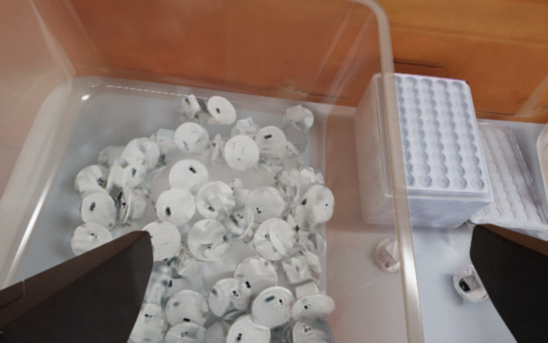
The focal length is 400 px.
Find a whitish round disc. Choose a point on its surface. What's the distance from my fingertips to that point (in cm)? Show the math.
Where the fingertips would meet: pixel (311, 246), depth ~ 10.8 cm
Whitish round disc: pixel (209, 231), depth ~ 31.8 cm
Forward = object depth - fingertip depth = 31.8 - 10.8 = 21.0 cm
Right of the fingertips ~ -6.2 cm
Down from the fingertips ~ 2.8 cm
Total distance = sqrt(forward**2 + right**2 + down**2) = sqrt(21.0**2 + (-6.2)**2 + 2.8**2) = 22.1 cm
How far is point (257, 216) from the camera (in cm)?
32.2
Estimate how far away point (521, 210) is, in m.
0.40
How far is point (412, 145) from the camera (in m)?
0.35
